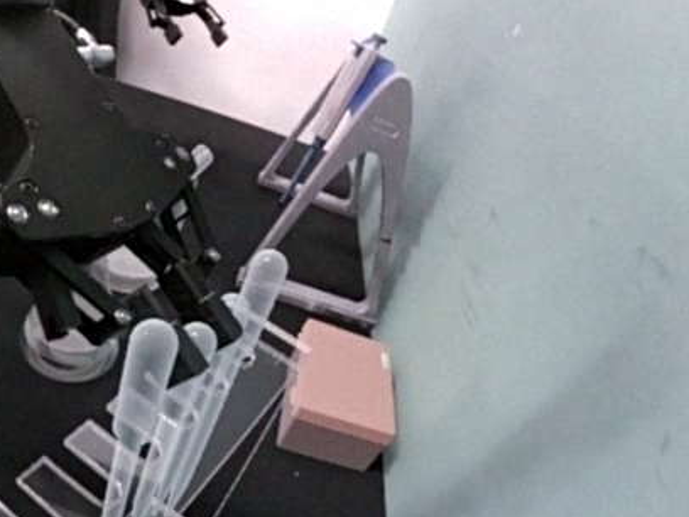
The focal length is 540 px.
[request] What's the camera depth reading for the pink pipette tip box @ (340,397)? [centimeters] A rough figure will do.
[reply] 42
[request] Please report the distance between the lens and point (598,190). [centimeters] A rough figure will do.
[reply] 29
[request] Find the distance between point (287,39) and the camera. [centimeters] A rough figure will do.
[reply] 126
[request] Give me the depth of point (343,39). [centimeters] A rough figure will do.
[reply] 127
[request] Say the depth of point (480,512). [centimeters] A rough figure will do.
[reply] 29
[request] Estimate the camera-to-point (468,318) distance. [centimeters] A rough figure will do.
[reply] 41
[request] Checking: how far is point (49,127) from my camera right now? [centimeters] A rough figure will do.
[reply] 15
